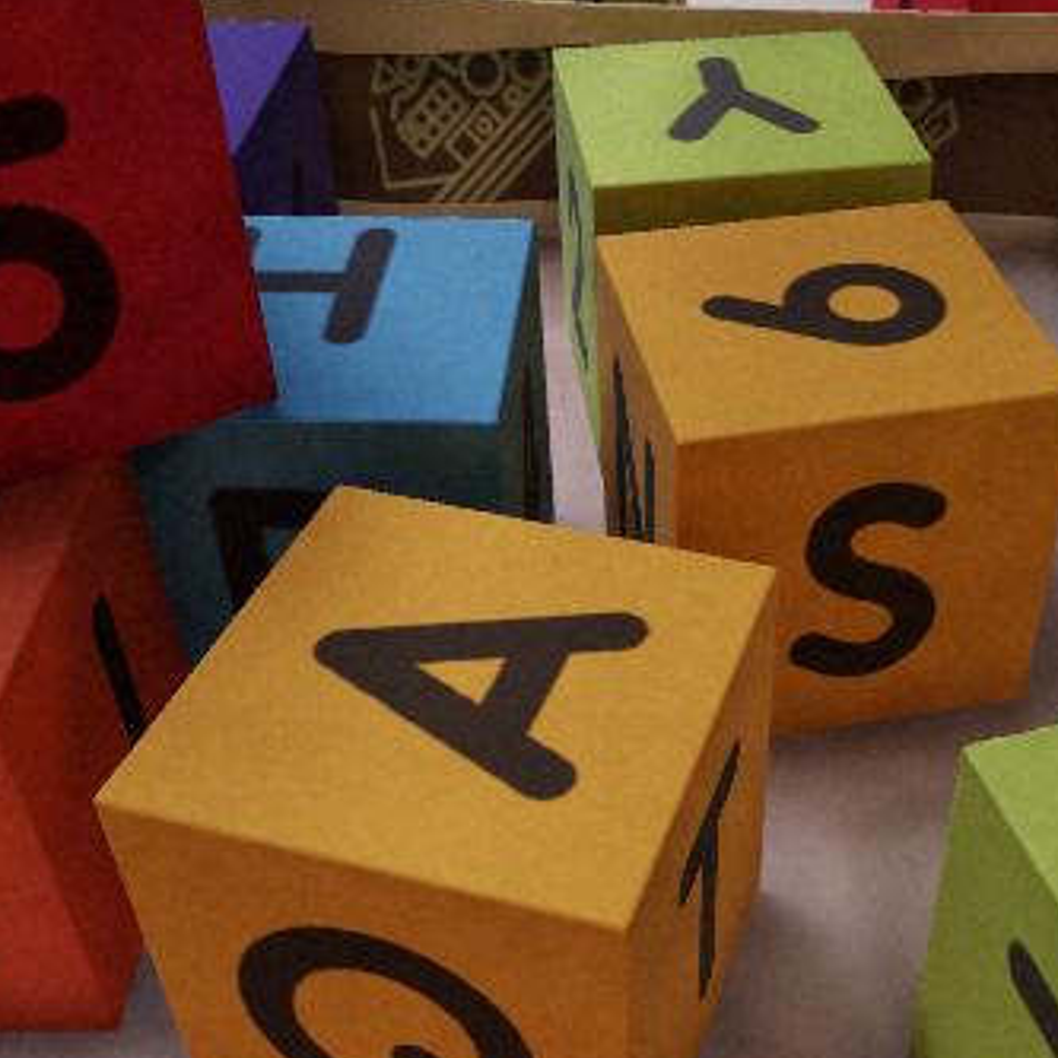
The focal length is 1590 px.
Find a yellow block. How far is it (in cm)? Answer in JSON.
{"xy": [792, 420], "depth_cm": 18.3}
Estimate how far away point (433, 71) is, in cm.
29.5
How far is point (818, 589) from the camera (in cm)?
20.0
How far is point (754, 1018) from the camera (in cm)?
18.5
